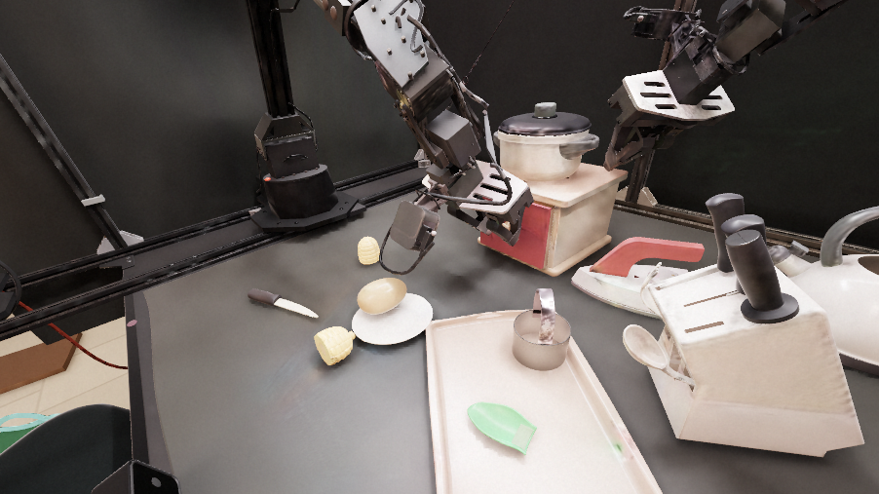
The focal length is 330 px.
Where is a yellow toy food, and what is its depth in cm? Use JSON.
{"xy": [340, 344], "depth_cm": 34.2}
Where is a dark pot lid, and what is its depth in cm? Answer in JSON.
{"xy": [571, 124], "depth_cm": 40.5}
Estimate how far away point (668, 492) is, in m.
0.23
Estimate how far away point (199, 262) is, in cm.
57.0
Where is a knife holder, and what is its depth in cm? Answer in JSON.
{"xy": [761, 407], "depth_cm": 22.3}
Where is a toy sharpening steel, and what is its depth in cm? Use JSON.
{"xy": [756, 310], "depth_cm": 19.1}
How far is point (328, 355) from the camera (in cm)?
33.7
